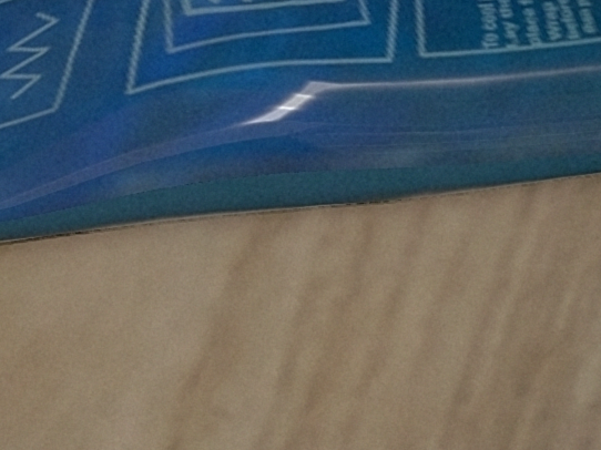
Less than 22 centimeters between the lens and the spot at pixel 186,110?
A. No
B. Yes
A.
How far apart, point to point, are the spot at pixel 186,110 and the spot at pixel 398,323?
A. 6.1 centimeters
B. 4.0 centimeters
B.
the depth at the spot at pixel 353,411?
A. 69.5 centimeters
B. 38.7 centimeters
B.
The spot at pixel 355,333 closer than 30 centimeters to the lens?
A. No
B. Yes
A.
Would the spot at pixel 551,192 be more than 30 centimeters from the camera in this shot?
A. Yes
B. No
A.
